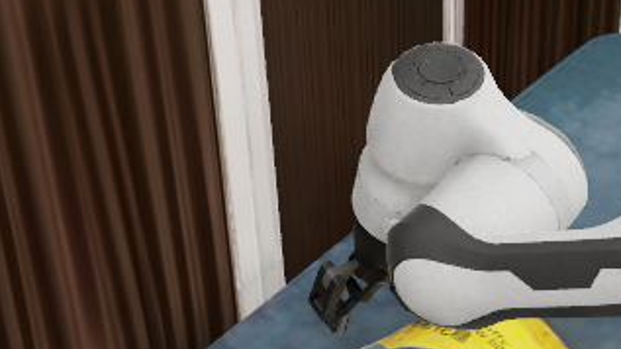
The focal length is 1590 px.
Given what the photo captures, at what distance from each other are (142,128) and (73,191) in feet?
0.342

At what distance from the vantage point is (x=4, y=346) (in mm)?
1710

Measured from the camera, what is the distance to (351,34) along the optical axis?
1.745 metres

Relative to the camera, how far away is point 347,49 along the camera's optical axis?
1764 mm

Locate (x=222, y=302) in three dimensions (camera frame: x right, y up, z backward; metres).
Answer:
(-0.110, -0.160, -1.987)

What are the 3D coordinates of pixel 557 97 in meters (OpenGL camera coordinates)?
(0.269, 0.084, -1.741)

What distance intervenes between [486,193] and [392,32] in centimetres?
58.2

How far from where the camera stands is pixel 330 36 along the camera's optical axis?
175.6 cm

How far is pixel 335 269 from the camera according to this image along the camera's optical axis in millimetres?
1364

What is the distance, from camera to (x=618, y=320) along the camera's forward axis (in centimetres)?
148.0

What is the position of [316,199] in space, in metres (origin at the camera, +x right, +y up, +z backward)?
(0.007, -0.030, -1.921)

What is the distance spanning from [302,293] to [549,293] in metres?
0.459

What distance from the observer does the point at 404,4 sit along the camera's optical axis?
170.1 centimetres

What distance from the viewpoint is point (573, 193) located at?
1.208 metres

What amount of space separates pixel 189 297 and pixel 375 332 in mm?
490

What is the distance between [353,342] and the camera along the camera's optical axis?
4.846 feet
